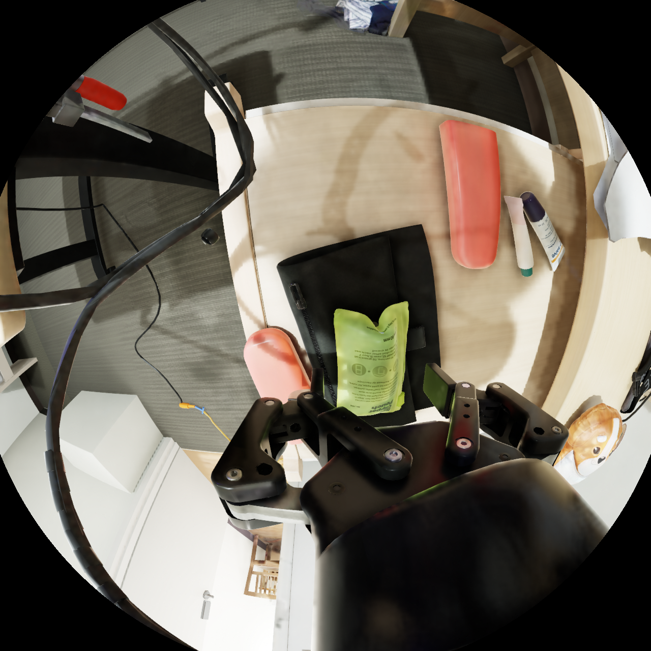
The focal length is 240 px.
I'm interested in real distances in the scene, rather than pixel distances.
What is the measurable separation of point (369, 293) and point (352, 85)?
0.92 m

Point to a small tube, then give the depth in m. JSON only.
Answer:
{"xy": [556, 245], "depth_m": 0.135}

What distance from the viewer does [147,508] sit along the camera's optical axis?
824 mm

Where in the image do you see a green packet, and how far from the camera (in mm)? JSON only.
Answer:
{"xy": [379, 373], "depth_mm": 159}

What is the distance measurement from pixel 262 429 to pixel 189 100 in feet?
3.76

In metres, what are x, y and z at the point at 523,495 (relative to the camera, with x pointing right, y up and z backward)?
(0.034, -0.029, -0.024)

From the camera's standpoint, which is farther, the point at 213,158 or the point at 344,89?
the point at 344,89

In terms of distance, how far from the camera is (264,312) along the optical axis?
0.579 feet

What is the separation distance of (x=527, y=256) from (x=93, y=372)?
2.02 metres

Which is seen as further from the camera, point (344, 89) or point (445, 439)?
point (344, 89)

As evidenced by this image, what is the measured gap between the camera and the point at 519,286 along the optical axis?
167 mm

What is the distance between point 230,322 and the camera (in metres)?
0.93

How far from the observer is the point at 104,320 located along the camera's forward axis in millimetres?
928

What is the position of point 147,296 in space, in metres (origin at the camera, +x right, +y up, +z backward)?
(-0.804, 0.132, -0.880)

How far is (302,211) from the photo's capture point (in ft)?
0.48

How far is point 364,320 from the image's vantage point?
0.505 ft

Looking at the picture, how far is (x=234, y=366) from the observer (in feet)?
3.36

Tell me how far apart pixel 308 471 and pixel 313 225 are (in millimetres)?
1222

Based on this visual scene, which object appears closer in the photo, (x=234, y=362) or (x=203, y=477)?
(x=234, y=362)
